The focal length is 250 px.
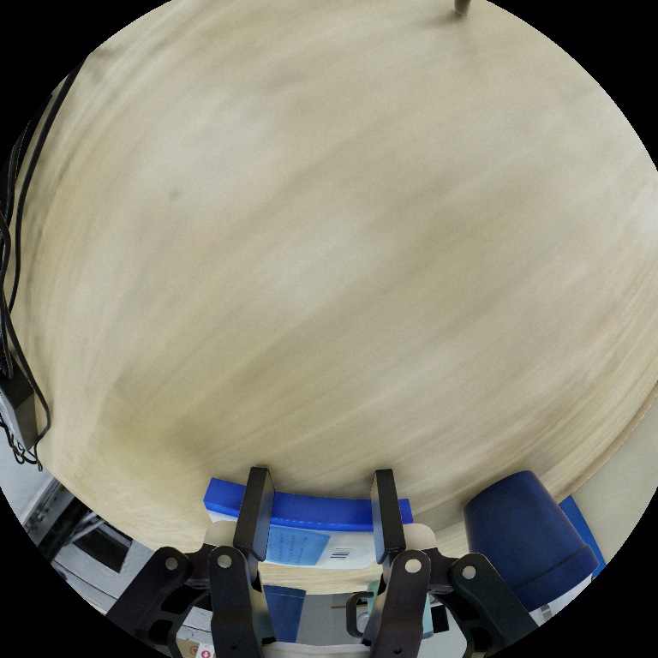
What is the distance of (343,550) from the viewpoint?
4.07 inches

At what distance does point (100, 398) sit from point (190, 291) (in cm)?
8.7

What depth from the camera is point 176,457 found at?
0.313 ft

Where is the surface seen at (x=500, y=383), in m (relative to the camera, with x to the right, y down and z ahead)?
(0.062, 0.020, 0.074)

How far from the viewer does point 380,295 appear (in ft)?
0.20

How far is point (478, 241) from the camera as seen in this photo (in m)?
0.06

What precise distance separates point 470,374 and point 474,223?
4.7 centimetres

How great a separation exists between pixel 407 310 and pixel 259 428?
6.4 cm

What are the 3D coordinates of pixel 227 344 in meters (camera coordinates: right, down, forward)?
(-0.029, 0.005, 0.069)

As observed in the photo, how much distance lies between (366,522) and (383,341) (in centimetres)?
8.9

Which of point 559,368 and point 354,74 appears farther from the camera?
point 559,368

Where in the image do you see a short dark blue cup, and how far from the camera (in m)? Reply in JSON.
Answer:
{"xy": [522, 501], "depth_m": 0.083}

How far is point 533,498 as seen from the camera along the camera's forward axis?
0.08 metres

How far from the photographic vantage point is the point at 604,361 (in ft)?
0.24

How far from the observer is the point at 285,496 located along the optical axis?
9.9 centimetres

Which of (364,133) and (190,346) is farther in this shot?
(190,346)

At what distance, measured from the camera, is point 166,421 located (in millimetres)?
85

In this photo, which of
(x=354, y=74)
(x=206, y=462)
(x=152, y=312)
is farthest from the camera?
(x=206, y=462)
